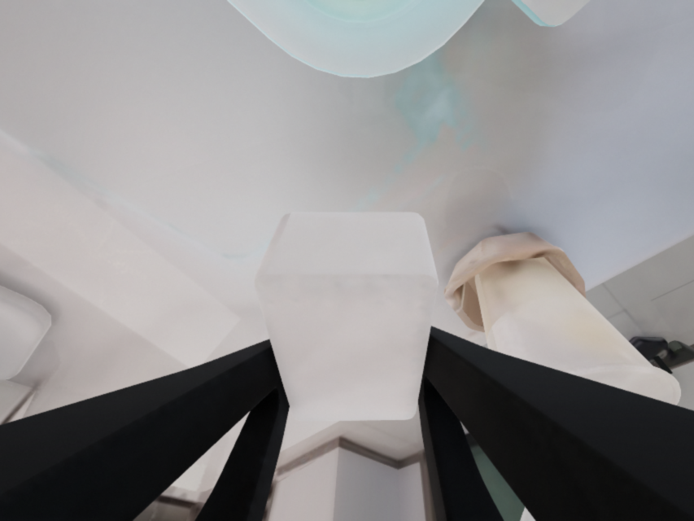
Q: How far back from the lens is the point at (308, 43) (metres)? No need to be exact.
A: It's roughly 0.08 metres from the lens.
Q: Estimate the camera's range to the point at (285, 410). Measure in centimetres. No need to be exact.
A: Around 8 centimetres.
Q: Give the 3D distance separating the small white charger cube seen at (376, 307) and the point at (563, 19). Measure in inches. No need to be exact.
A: Close to 4 inches.
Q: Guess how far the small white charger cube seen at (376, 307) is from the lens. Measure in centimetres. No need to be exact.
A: 6 centimetres, roughly.
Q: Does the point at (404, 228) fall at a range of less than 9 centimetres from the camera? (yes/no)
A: yes
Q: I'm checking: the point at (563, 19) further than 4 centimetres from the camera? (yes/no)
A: yes
